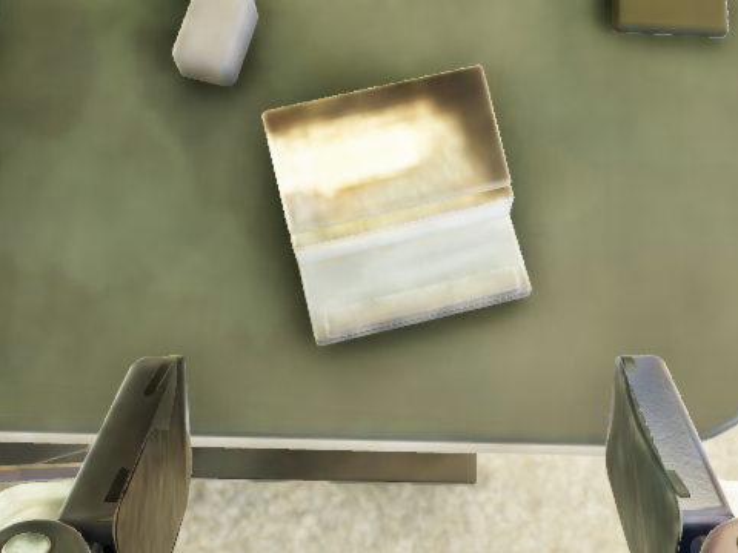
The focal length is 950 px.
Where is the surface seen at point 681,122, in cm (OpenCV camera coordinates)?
(6.6, -3.3, 19.7)

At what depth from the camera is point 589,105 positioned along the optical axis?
0.653ft

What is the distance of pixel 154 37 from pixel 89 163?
1.25 inches

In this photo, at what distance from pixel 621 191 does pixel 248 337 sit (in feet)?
0.267

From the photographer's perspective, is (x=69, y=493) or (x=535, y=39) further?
(x=535, y=39)

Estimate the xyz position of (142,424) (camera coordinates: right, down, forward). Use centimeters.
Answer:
(-3.0, 1.9, 12.6)

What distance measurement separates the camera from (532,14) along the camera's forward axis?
0.676 ft

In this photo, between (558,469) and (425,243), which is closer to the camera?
(425,243)

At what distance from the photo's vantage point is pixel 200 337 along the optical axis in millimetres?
188

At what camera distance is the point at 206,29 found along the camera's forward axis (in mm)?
197

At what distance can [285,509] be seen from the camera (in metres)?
0.922

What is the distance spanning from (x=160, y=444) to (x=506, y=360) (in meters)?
0.077

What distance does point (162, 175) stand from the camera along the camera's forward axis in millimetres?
198

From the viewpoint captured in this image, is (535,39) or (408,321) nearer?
(408,321)

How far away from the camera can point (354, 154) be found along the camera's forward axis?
178 millimetres

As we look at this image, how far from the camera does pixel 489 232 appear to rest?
186mm

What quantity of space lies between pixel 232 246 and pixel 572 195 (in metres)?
0.070
